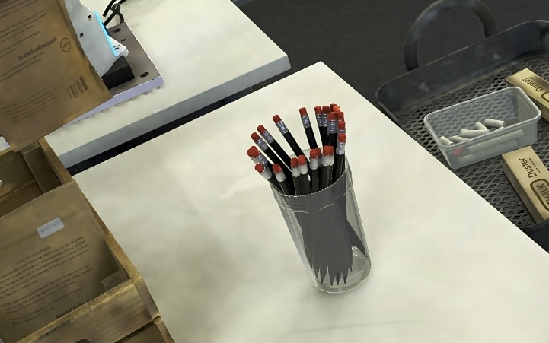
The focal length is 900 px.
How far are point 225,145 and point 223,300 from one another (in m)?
0.30

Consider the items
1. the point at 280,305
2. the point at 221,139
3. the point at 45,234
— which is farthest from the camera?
the point at 221,139

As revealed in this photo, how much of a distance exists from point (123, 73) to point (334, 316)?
0.63 metres

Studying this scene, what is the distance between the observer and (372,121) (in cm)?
115.5

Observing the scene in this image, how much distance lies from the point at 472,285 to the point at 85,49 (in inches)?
28.62

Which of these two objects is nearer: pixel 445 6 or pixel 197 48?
pixel 445 6

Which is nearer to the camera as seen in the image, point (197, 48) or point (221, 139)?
point (221, 139)

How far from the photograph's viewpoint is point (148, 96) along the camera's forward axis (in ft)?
4.44

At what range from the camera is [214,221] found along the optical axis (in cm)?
107.9

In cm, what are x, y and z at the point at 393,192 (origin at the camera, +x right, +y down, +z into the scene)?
(13.6, 2.4, 102.6)

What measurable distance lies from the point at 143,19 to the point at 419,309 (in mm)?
904

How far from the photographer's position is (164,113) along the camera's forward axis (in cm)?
131.3

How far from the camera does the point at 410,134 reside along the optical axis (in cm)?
116.0

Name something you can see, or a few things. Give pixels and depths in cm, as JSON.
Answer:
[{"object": "trolley", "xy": [448, 73], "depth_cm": 130.5}, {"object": "clear glass", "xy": [323, 236], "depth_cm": 86.6}, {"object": "light wooden board rubber", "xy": [531, 173], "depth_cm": 106.7}]

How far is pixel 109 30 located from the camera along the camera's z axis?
155.0 centimetres

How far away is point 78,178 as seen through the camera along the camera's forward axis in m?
1.25

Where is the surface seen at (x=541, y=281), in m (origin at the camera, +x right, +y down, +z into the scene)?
(0.254, 0.105, 0.852)

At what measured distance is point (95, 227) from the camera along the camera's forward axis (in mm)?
866
